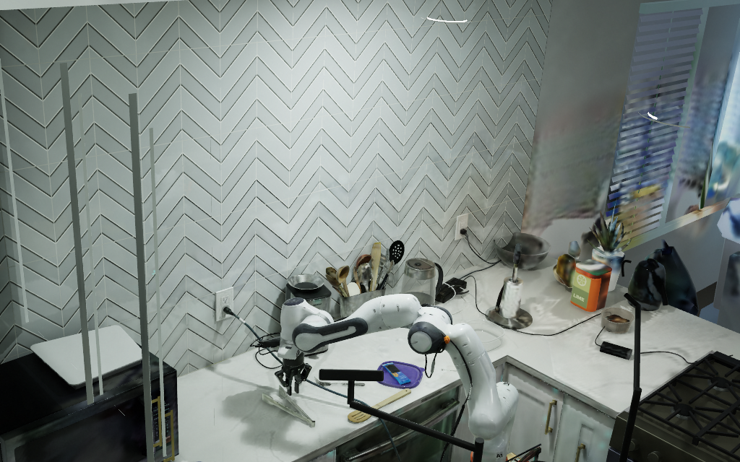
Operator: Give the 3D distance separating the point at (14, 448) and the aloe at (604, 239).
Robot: Roughly 270 cm.
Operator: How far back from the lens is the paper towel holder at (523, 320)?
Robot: Roughly 364 cm.
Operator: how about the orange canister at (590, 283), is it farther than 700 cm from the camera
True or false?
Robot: False.
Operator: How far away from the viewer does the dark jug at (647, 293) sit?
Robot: Roughly 378 cm.
